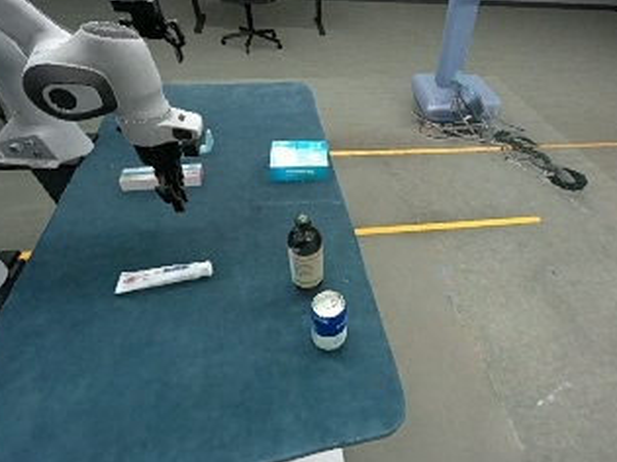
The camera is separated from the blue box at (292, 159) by 106.6cm.
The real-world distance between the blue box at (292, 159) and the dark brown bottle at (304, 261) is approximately 45.8cm.
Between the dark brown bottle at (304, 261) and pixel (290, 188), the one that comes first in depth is the dark brown bottle at (304, 261).
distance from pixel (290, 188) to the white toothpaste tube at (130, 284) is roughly 45.4cm
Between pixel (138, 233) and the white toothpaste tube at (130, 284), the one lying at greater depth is pixel (138, 233).
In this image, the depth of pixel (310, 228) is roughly 66.7cm.
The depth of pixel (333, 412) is 59.1cm.
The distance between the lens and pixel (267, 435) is 57.9cm.
